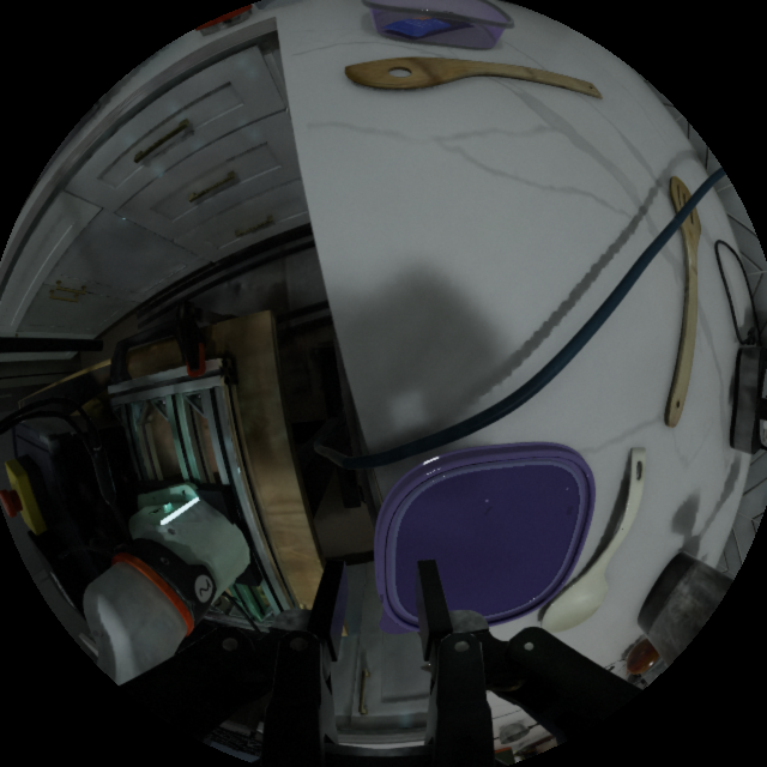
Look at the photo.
[request] To have my jaws aim straight at the point at (451, 364), which way in my camera view: up or down?
[reply] up
[request] The point at (340, 236) sits on which side of the fingers, left or right?
[reply] left
[request] What's the image-vertical offset of the light wooden spoon at pixel (678, 390) from the gripper's line in the wrist camera?
[reply] 6.9 cm up
[request] Compute the up-down displacement of the point at (340, 236) from the gripper's pointing axis in the gripper's own frame.
[reply] 16.0 cm up
[request] Report fingertip-to-point at (299, 494) range.
[reply] around 30.5 cm
[request] can u tell if the light wooden spoon at pixel (678, 390) is left or right of gripper
[reply] right
